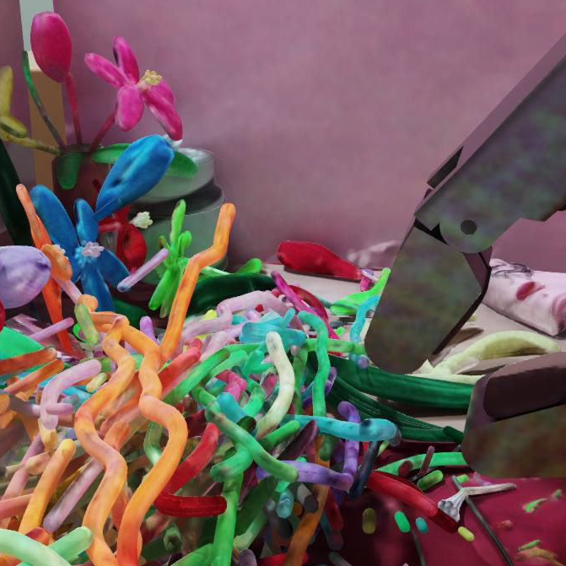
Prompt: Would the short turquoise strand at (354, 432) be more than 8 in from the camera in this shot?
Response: yes

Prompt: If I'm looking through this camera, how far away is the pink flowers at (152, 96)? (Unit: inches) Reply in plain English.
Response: 28.8 in.

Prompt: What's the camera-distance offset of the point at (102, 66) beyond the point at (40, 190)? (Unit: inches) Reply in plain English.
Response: Just about 4.1 in.

